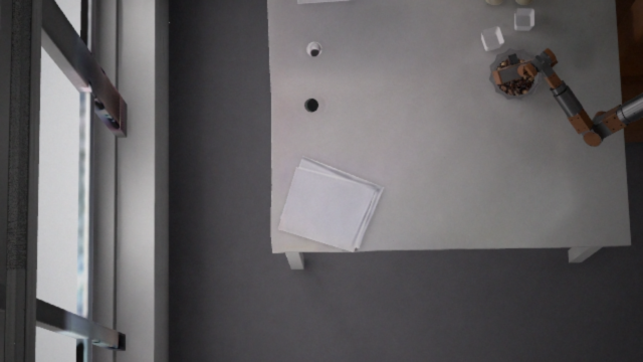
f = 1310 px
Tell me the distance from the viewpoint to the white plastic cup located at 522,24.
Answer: roughly 4.53 metres
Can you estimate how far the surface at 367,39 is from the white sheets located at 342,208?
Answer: roughly 0.60 metres
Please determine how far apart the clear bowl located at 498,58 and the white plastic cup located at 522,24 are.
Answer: roughly 0.17 metres
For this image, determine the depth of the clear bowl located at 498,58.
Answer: roughly 4.46 metres
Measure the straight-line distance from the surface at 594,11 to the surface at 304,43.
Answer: roughly 1.01 metres
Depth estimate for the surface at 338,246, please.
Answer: roughly 4.40 metres
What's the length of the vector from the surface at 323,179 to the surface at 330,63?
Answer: roughly 0.41 metres
